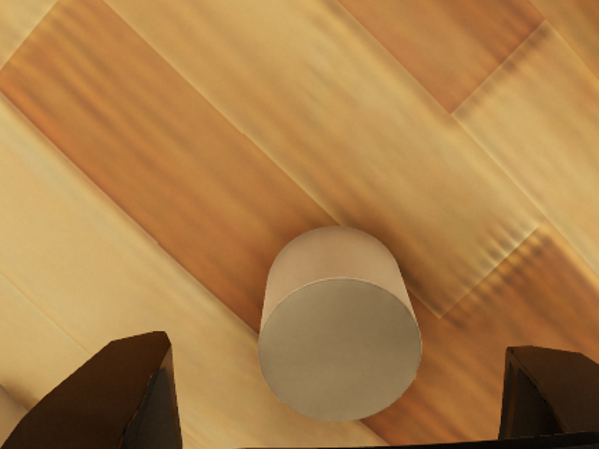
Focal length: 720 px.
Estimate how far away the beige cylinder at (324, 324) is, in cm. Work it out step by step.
Physical size ≈ 2.7 cm
Edge pixels: (260, 324), (417, 324)
Apparent size = 417 - 260 = 157 px
Depth = focal length · physical size / apparent size = 720 · 2.7 / 157 = 12.4 cm
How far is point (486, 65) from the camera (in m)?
0.14
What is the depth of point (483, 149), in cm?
14.2
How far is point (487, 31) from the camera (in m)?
0.14
